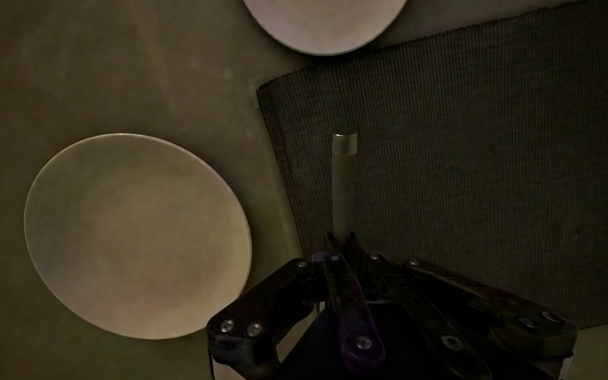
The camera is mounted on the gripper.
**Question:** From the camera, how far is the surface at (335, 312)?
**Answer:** Approx. 7.8cm

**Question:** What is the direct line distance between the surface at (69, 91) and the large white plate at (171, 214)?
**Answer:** Approx. 13.4cm

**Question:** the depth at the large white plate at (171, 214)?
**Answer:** Approx. 19.8cm

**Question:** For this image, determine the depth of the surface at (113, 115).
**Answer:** Approx. 18.8cm

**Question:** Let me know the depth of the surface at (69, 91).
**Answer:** Approx. 18.2cm

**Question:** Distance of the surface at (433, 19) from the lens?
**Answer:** Approx. 18.7cm

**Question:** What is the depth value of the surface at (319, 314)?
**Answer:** Approx. 8.6cm

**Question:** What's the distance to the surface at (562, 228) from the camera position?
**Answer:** Approx. 23.2cm

